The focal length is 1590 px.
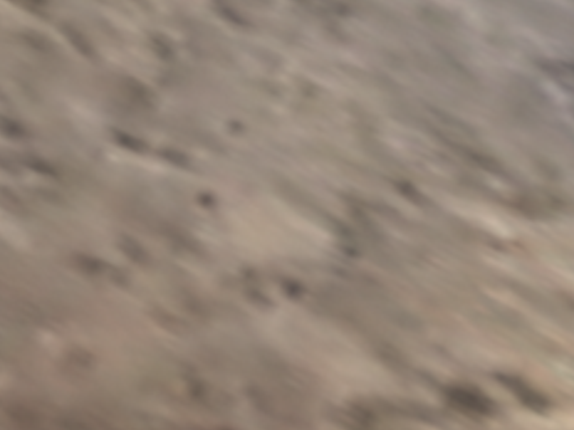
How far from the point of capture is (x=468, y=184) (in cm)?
25.5

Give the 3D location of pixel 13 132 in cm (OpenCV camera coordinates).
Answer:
(-4.5, -1.4, 26.7)

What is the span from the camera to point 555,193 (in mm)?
252

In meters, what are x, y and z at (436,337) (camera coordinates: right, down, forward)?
(0.023, 0.019, 0.244)

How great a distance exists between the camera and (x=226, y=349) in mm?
246

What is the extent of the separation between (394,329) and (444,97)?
0.042 metres

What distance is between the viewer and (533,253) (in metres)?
0.248

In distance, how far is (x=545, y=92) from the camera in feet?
0.856

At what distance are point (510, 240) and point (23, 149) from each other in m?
0.082

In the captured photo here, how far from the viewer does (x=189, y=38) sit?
10.71 inches

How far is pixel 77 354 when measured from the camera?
249 millimetres

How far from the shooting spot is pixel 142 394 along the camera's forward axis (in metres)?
0.245

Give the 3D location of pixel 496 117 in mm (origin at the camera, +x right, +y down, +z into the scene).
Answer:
(34, -16, 260)

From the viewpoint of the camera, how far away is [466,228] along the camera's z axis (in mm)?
251
